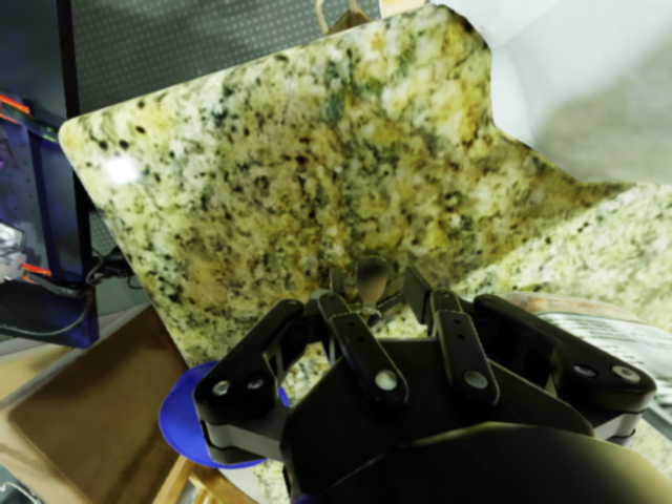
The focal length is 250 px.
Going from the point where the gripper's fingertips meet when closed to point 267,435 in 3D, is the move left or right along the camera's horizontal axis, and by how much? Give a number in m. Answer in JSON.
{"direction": "left", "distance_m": 0.044}

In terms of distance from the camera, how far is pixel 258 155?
167 mm

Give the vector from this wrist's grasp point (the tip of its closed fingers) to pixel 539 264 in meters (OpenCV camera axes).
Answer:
(0.135, -0.009, 0.023)

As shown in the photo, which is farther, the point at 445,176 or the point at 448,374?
the point at 445,176

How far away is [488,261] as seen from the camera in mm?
193

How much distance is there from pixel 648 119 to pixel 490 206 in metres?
0.086

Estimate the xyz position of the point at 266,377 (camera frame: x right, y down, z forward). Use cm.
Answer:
(-2.2, 3.9, 7.6)

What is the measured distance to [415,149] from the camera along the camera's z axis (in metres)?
0.166

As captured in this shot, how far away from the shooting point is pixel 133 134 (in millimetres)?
162

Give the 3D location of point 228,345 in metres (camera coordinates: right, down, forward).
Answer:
(-0.096, 0.084, 0.219)

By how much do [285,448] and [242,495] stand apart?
1.005m

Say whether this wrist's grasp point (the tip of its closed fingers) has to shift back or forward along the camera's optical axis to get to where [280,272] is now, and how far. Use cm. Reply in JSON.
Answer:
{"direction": "forward", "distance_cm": 2.5}

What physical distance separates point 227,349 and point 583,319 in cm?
26.7

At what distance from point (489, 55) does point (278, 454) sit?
221 mm

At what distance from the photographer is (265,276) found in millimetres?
196

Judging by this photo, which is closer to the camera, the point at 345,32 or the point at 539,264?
the point at 345,32

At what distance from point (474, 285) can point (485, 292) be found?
0.013 metres

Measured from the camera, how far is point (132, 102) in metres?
0.159

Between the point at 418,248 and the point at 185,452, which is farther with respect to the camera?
the point at 185,452

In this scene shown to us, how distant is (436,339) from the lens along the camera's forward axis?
0.095m

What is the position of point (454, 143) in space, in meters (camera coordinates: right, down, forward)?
(0.079, -0.073, 0.164)

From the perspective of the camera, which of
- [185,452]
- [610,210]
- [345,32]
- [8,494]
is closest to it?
[345,32]

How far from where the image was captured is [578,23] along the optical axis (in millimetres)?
94

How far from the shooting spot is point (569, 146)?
0.461ft

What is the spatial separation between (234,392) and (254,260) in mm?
130

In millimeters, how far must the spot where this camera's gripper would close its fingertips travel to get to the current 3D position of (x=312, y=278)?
51

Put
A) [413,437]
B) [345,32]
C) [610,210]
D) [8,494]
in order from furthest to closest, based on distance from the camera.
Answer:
[8,494]
[610,210]
[345,32]
[413,437]
